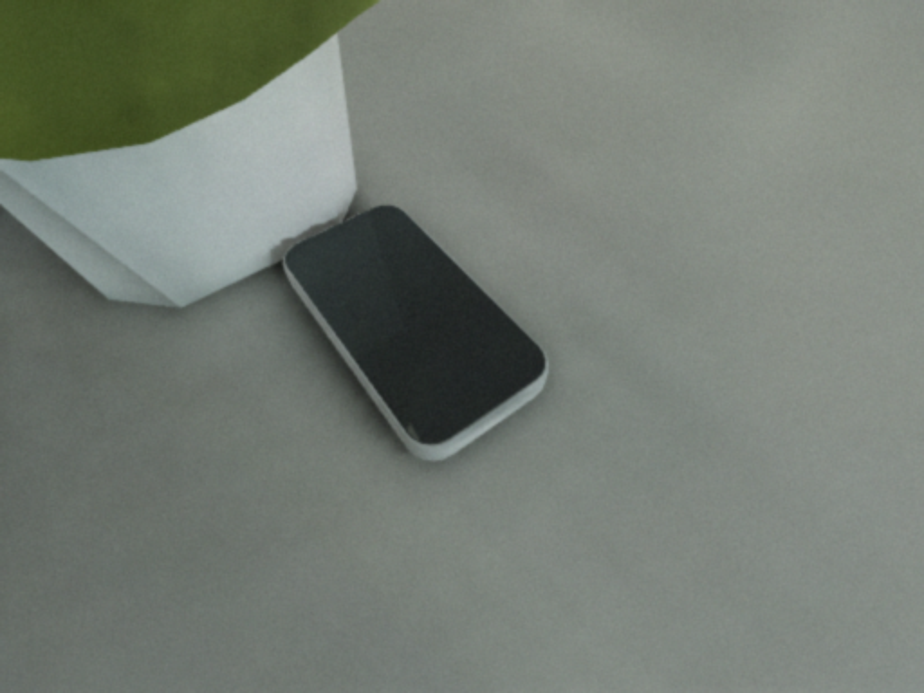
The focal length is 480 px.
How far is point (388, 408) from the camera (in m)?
0.169
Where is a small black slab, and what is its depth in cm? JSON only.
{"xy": [484, 372], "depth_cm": 17.6}
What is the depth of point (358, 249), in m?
0.212
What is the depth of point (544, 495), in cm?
16.5
